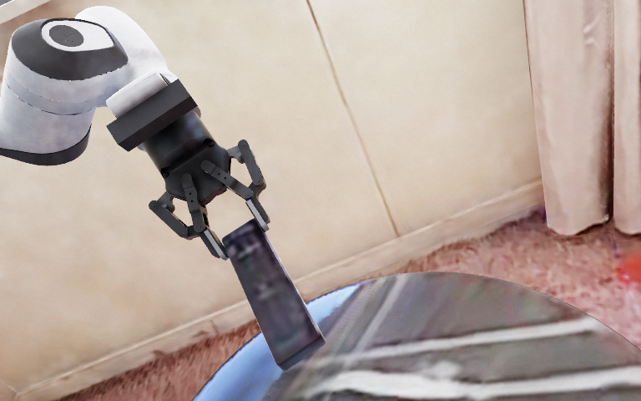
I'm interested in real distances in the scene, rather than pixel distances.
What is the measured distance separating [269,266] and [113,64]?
28.2 centimetres

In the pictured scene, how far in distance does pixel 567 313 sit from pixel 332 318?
0.804 ft

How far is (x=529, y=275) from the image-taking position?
1.113 metres

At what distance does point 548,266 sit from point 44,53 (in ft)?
3.560

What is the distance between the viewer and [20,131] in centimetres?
52.5

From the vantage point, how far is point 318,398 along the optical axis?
46.9cm

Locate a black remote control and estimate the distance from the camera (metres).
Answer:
[271,299], 0.465 metres

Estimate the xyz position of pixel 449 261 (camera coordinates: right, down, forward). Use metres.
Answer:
(0.342, 0.163, 1.241)

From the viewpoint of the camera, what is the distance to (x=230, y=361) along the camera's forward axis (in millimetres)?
554

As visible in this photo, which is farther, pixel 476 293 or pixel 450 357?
pixel 476 293

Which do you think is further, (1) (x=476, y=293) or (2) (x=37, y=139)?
(2) (x=37, y=139)

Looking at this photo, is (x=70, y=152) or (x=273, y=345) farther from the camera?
(x=70, y=152)

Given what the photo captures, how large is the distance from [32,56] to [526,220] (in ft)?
3.826

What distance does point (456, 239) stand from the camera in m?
1.297

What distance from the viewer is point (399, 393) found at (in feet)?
1.446

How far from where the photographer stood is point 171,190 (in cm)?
53.9

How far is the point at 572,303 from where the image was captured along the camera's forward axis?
1014mm

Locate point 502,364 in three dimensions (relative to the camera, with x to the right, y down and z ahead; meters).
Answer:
(0.165, 0.149, 0.426)
